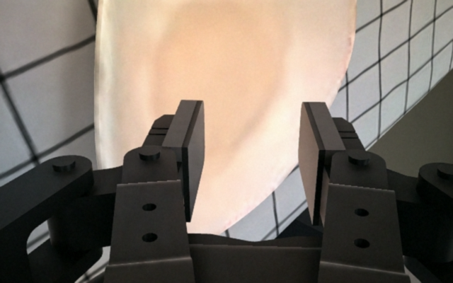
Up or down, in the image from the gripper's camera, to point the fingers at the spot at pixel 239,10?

Up.

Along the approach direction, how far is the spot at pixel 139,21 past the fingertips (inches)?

3.2 inches.

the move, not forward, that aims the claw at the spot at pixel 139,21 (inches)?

2.0 inches to the left / 0.7 inches up.

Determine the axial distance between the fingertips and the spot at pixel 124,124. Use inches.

2.6 inches.

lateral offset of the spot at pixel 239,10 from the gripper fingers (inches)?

0.3 inches to the left.

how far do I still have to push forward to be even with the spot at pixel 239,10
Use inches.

5.3 inches.

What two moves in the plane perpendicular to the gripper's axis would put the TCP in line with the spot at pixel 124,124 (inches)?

2.2 inches to the left / 1.0 inches down.

